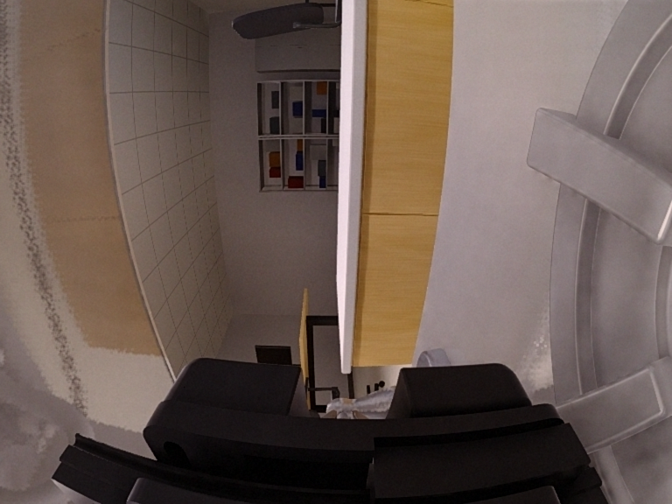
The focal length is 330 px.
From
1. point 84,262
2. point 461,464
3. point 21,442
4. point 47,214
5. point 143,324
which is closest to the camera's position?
point 461,464

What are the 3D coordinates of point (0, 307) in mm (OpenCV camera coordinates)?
(-136, 23, 81)

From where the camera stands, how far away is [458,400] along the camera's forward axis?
4.1 cm

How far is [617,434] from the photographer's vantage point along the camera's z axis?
1.51 inches

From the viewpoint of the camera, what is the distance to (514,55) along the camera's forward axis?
0.089 m

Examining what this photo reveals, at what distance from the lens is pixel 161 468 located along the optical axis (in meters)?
0.034

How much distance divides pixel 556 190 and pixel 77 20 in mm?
226

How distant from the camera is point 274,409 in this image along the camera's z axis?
0.040 metres

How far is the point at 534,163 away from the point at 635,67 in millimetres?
38

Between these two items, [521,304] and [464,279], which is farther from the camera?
[464,279]

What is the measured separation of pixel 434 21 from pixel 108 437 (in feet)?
2.399

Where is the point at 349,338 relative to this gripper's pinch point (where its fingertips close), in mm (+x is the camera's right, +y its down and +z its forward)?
(30, 135, 653)

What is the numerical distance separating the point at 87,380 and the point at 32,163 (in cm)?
11.7

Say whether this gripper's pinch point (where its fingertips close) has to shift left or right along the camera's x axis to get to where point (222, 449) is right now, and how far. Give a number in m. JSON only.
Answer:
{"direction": "left", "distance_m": 0.018}

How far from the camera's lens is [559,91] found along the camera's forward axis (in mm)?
70

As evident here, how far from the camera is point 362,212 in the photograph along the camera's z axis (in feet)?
2.188

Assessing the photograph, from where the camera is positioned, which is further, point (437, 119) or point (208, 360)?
point (437, 119)

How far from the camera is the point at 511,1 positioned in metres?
0.082

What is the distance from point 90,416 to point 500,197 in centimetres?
23.1

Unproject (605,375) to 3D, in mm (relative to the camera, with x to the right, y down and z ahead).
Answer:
(63, 29, 54)

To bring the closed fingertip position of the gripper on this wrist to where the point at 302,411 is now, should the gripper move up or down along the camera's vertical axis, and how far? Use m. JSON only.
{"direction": "up", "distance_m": 0.054}

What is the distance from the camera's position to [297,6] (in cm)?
147.7

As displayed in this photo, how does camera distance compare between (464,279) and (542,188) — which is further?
(464,279)

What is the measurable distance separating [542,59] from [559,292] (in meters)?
0.070

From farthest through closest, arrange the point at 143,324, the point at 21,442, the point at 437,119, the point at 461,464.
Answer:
the point at 437,119 > the point at 143,324 > the point at 21,442 > the point at 461,464

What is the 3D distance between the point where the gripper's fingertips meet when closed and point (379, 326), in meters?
0.671

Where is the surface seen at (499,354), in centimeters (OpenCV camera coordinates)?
(6.2, 3.9, 11.0)
